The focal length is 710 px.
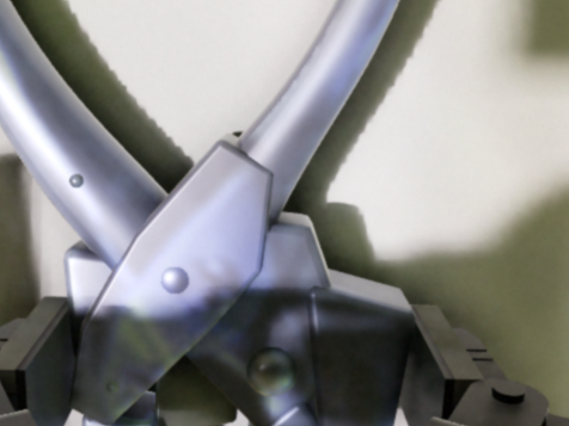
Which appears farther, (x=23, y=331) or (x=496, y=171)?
(x=496, y=171)

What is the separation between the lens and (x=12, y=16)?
13.6cm

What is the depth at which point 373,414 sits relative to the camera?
0.141 metres

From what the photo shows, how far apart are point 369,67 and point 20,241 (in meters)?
0.084

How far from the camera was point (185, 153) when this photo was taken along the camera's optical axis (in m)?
0.152

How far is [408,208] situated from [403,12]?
0.136 ft

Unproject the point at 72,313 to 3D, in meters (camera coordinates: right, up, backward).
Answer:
(-0.042, -0.020, -0.140)

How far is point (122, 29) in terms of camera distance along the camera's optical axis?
14.7 centimetres

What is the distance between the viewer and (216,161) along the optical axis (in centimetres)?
13.1

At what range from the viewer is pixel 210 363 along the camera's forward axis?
140mm

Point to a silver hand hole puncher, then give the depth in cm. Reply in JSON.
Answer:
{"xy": [221, 238], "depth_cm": 13.4}

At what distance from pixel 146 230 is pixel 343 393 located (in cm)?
5.0

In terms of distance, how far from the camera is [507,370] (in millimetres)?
163

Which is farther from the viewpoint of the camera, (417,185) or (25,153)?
(417,185)

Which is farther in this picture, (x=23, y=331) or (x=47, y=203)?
(x=47, y=203)

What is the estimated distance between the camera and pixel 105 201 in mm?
133

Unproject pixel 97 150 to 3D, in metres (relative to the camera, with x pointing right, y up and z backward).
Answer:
(-0.035, 0.012, -0.134)

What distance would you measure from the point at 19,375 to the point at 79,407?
0.028 m
